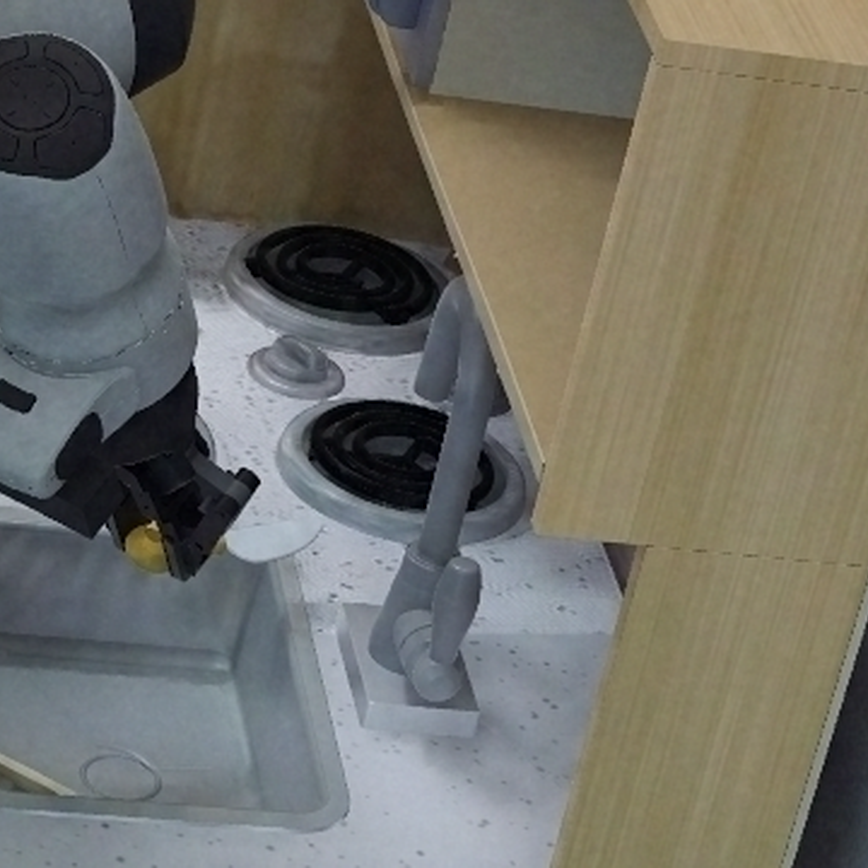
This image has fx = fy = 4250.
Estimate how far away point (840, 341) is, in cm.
181.0
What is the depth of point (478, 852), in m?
1.989
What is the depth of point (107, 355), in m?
1.854
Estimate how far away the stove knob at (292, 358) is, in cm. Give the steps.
Physical size: about 3.6 cm
Endpoints: (270, 347), (327, 376)
Apparent size = sqrt((327 - 270)^2 + (376 - 347)^2) = 64 px
Depth = focal length * physical size / apparent size = 4250 * 3.6 / 64 = 239.1 cm
